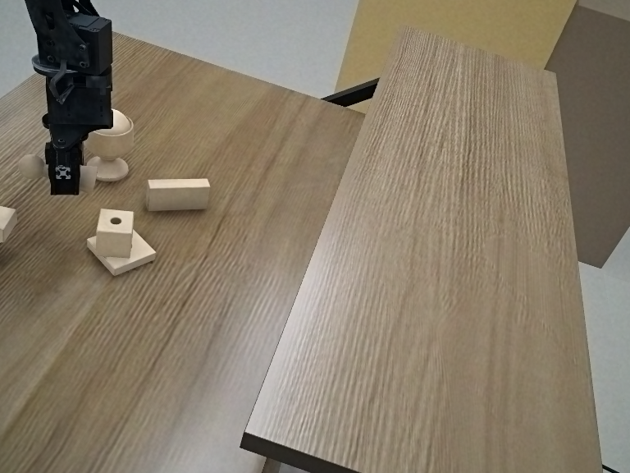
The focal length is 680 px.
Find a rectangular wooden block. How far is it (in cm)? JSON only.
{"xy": [199, 193], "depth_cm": 68.0}
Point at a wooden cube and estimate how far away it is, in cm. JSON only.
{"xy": [111, 222], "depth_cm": 59.2}
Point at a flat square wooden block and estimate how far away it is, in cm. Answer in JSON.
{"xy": [139, 248], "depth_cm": 61.8}
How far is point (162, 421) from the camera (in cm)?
49.9
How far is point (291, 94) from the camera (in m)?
0.923
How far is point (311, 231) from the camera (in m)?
0.708
